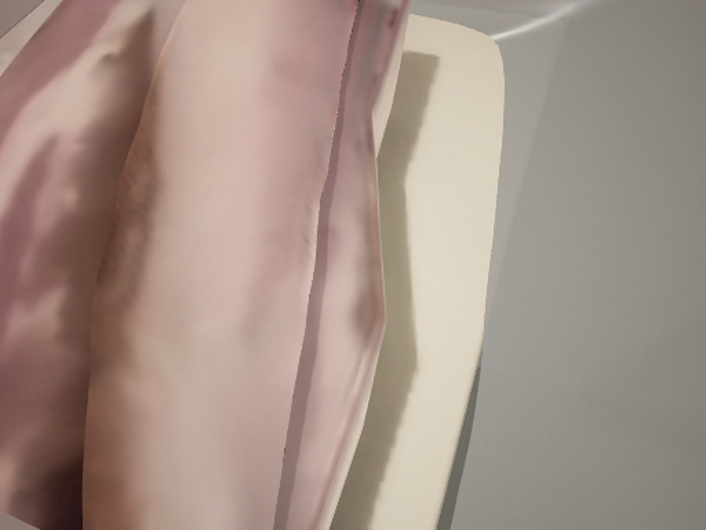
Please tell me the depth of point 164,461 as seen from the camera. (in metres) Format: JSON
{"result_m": 0.275}
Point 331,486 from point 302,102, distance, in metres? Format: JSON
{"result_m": 0.087}
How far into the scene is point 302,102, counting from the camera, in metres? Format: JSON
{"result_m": 0.333}
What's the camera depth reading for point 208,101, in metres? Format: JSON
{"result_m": 0.331}
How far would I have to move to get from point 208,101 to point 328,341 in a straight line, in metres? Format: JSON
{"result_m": 0.060}
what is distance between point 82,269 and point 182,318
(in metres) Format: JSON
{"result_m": 0.026}
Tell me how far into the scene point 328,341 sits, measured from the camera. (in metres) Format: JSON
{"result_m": 0.309}
